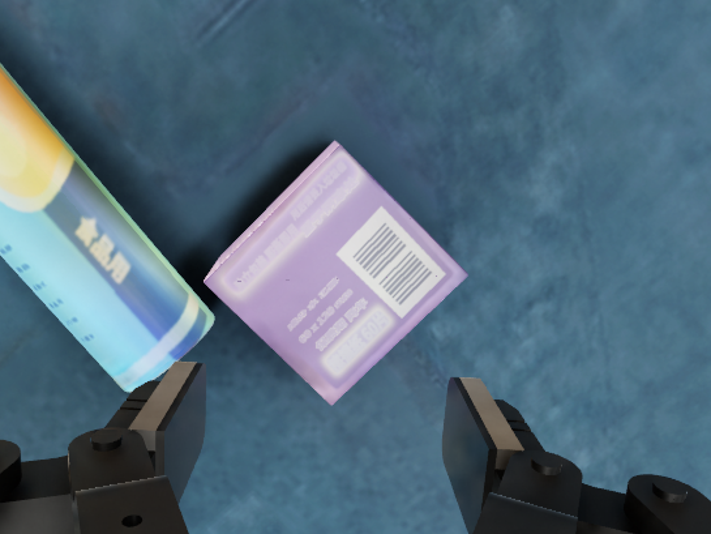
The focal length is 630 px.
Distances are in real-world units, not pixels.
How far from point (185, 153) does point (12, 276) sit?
0.091 m

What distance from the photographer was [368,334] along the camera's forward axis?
0.233 meters

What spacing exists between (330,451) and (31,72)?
0.204m

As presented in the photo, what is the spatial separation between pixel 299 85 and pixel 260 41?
0.075 feet

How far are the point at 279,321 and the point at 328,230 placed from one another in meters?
0.038

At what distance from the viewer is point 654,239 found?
0.916ft

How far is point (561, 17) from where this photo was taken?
0.256 metres

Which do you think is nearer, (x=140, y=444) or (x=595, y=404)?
(x=140, y=444)

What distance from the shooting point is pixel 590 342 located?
0.288 metres

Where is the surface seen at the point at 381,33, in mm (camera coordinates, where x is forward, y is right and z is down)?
(252, 10, -93)

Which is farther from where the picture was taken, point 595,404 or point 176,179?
point 595,404

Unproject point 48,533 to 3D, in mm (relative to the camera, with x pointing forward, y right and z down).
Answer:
(100, -49, 42)

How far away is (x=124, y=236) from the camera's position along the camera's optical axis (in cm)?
23.1

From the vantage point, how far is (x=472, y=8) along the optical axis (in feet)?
0.828

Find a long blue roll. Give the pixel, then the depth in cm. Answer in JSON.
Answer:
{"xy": [5, 178], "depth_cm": 21.2}

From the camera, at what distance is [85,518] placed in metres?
0.078

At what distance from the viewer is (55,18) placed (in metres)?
0.243

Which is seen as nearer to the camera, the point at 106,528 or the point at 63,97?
the point at 106,528

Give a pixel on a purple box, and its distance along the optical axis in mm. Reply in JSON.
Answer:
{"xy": [326, 277], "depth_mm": 227}
